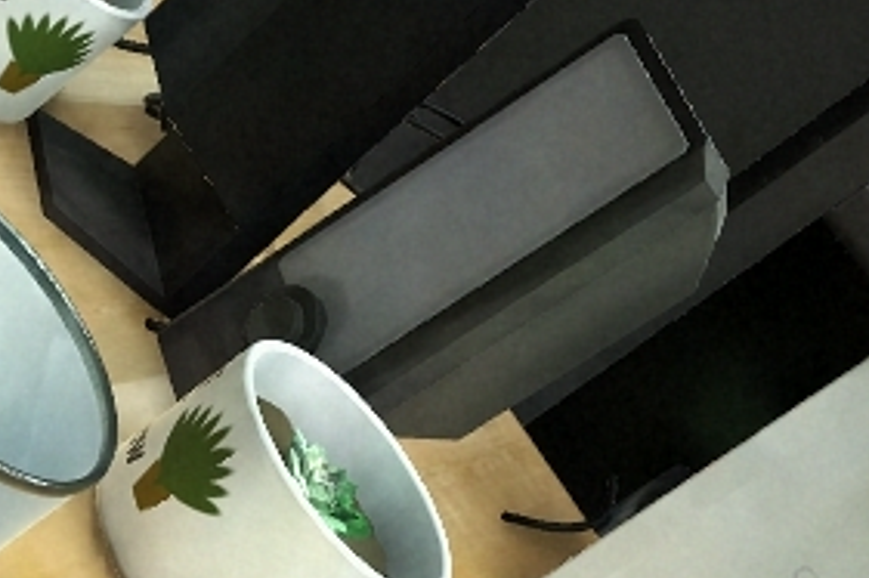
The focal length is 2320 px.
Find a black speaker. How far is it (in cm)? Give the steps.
Position in the image: (462, 264)
Opposite edges: (385, 176), (531, 395)
Size in the image = sqrt((531 - 385)^2 + (395 - 176)^2) = 263 px
Real size ≈ 7.7 cm
Distance from the camera = focal length * real size / size in the image = 2320 * 7.7 / 263 = 67.9 cm
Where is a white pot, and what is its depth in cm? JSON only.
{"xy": [267, 545], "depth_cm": 56.7}
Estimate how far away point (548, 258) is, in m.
0.63
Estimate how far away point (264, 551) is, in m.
0.57
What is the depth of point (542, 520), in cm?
84.5
